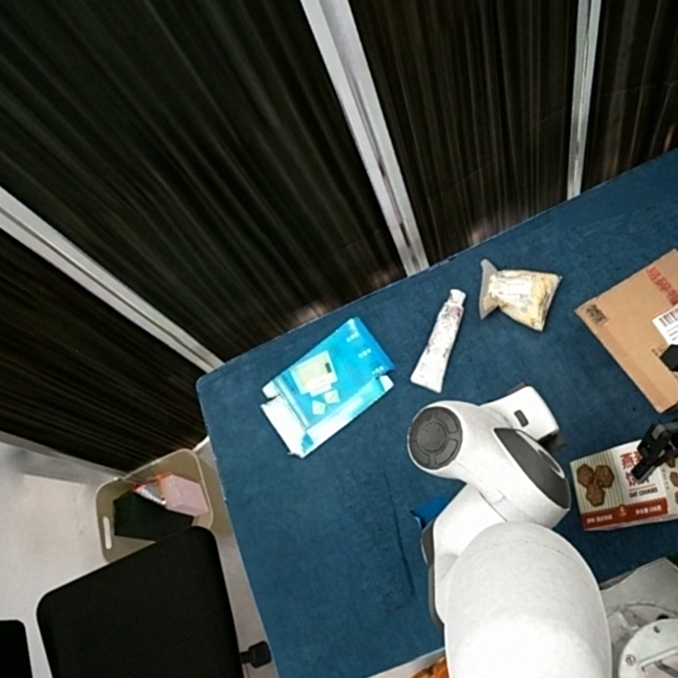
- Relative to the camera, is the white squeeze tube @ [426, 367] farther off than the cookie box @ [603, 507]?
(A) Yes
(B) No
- A
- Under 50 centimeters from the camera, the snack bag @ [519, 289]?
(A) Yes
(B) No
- B
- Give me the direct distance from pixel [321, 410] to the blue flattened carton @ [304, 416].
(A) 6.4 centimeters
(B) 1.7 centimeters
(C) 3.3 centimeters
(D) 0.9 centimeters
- C
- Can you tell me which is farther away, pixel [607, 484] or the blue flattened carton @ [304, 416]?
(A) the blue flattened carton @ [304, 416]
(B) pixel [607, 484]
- A
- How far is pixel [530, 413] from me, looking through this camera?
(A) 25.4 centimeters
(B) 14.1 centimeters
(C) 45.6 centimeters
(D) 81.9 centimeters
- D
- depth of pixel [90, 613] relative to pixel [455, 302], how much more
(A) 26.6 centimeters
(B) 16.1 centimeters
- A
